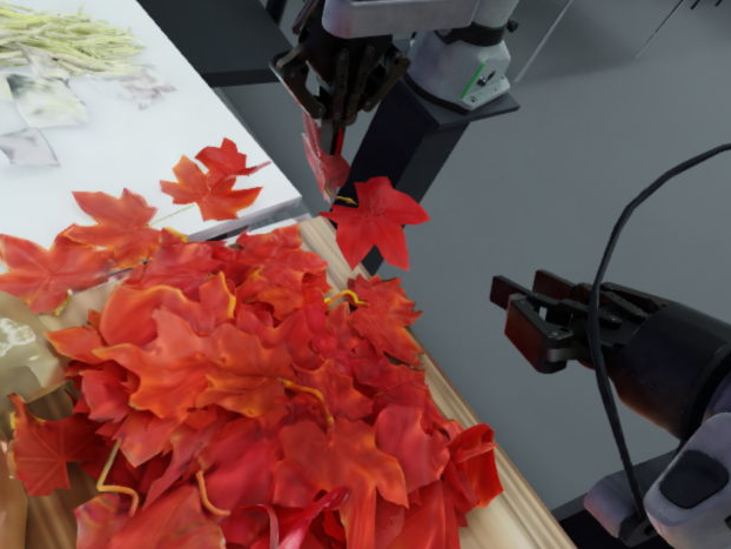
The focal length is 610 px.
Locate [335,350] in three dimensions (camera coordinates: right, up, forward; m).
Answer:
(-0.034, -0.087, 0.690)

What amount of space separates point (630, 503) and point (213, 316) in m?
0.43

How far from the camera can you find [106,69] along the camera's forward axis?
0.86 m

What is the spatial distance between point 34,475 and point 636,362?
449mm

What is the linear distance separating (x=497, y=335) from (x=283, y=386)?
1.42 m

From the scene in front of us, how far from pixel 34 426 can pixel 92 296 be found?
0.18 metres

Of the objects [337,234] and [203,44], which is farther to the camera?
[203,44]

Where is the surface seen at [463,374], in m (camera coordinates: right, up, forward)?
(0.279, -0.286, 1.755)

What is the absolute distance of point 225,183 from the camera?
0.82 meters

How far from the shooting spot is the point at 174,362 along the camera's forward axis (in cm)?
55.1

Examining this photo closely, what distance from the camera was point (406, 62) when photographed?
1.782 feet

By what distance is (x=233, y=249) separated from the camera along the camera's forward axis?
2.443ft

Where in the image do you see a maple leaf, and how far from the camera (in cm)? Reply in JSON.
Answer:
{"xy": [307, 474], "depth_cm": 50.9}

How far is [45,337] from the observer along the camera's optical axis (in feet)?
1.90

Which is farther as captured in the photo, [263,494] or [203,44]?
[203,44]

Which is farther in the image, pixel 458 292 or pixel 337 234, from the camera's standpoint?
pixel 458 292

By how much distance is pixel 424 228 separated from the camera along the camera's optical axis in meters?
2.06

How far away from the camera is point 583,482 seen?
168.3cm
